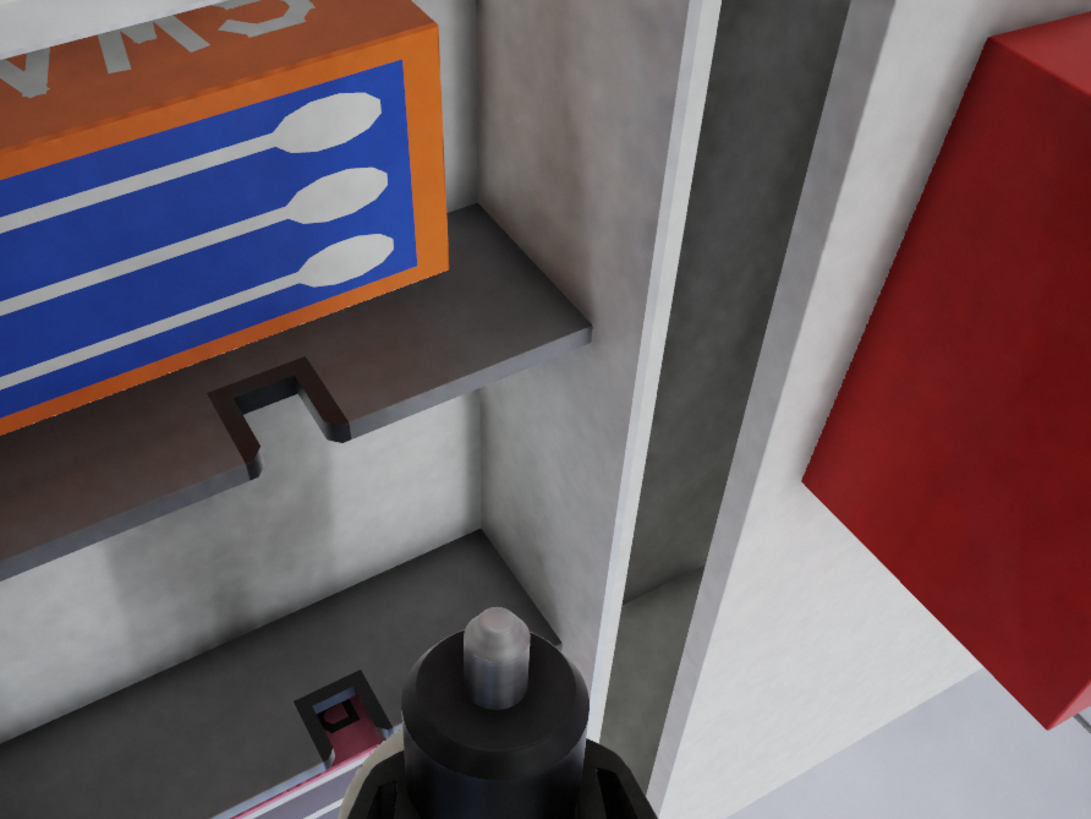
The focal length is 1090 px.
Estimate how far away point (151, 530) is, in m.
0.207
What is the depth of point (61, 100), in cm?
11.5
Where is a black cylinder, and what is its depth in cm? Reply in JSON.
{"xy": [520, 770], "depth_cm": 13.0}
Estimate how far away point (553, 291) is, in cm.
17.6
